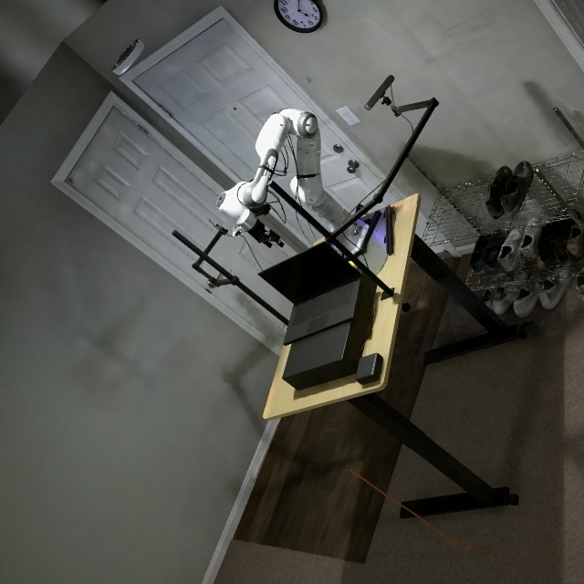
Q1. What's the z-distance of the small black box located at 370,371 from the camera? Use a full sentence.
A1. Relative to the camera, the small black box located at 370,371 sits at a depth of 9.6 feet.

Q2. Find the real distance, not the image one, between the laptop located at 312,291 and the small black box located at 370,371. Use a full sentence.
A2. Taking depth into account, the laptop located at 312,291 and the small black box located at 370,371 are 1.9 feet apart.

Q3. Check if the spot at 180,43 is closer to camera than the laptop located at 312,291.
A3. Nope

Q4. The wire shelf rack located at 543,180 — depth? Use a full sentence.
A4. In camera coordinates, the wire shelf rack located at 543,180 has a depth of 11.0 feet.

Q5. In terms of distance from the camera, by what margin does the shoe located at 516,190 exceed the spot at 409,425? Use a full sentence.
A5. The shoe located at 516,190 is farther from the camera than the spot at 409,425 by 2.0 feet.

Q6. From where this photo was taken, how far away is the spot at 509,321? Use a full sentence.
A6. The distance from the camera to the spot at 509,321 is 13.7 feet.

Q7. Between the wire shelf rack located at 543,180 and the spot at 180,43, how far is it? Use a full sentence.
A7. Taking depth into account, the spot at 180,43 and the wire shelf rack located at 543,180 are 6.8 feet apart.

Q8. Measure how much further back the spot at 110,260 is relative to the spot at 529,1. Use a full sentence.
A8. In this image, the spot at 110,260 is behind the spot at 529,1 by roughly 4.4 feet.

